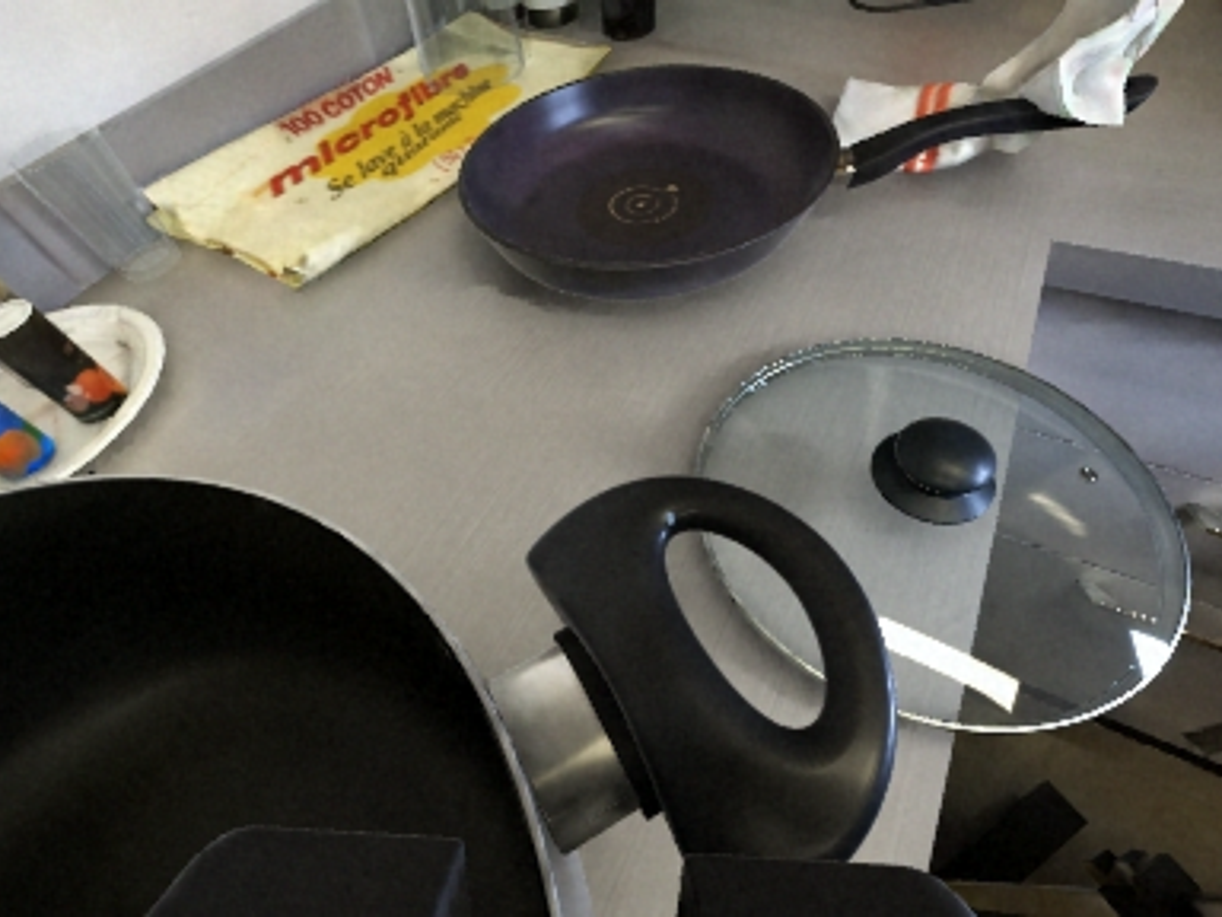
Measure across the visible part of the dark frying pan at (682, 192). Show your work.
Actual span ≈ 43.4 cm
Opposite edges: (467, 219), (1037, 105)
Span in the image = √((1037 - 467)² + (219 - 105)²) = 581 px
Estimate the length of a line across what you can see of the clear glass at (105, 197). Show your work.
Actual span ≈ 6.8 cm
Opposite edges: (73, 230), (128, 175)
Span in the image = √((128 - 73)² + (230 - 175)²) = 78 px
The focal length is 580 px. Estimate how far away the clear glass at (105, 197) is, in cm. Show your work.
Distance = focal length · actual span / span in the image = 580 · 6.8 / 78 = 50.6 cm
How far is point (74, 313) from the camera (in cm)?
51.8
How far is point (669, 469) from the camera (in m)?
0.37
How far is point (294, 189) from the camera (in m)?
0.62
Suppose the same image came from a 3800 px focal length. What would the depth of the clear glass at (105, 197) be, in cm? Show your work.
Distance = focal length · actual span / span in the image = 3800 · 6.8 / 78 = 331.3 cm
